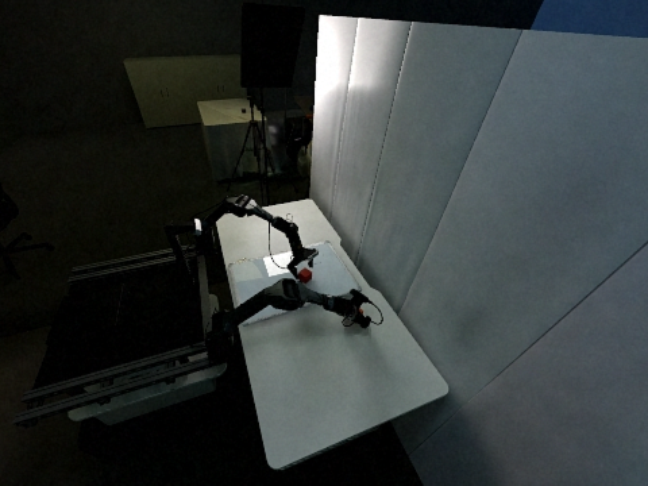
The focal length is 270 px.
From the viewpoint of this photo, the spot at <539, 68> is 62.0 cm away.
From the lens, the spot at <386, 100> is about 107.5 cm away.
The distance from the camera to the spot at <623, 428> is 63.0 cm.
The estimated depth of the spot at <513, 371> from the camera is 82.5 cm.
